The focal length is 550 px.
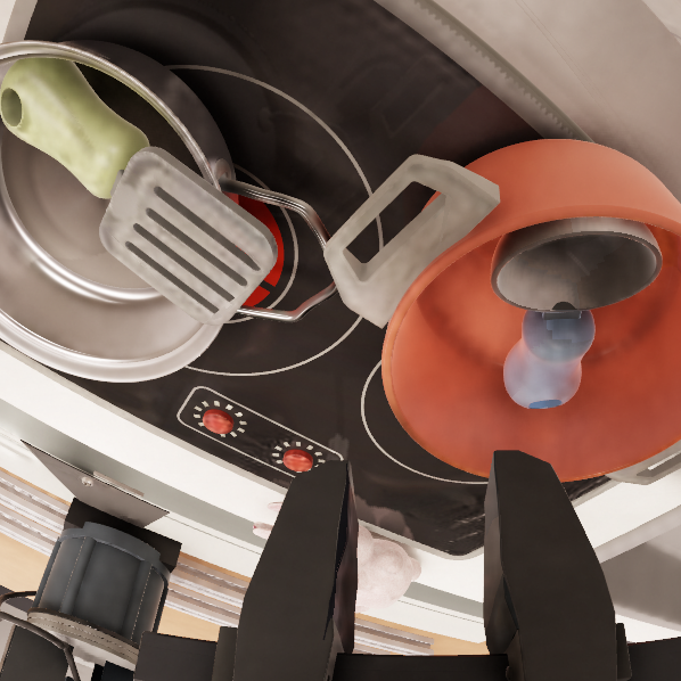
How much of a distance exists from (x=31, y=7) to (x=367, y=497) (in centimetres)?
22.0

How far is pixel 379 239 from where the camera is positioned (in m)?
0.147

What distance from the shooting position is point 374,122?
12.5cm

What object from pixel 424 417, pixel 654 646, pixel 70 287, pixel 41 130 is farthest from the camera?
pixel 70 287

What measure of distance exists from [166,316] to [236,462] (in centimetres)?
9.1

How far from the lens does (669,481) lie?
0.691ft

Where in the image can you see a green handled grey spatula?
(166,236)

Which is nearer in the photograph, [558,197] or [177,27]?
[558,197]

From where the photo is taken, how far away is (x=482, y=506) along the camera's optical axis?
0.230 meters

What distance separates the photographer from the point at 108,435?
0.782 feet

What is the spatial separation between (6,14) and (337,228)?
0.116 metres

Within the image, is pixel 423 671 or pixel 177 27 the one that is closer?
pixel 423 671

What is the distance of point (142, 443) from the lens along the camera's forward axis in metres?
0.238

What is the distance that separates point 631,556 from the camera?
342 millimetres

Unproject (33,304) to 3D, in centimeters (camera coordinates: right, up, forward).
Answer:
(-9.8, 1.2, 15.8)

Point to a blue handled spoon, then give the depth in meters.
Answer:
(534,275), 0.118 meters

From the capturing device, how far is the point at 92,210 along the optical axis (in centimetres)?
15.0

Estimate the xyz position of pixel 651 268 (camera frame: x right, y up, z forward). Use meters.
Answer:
(0.063, 0.016, 0.099)
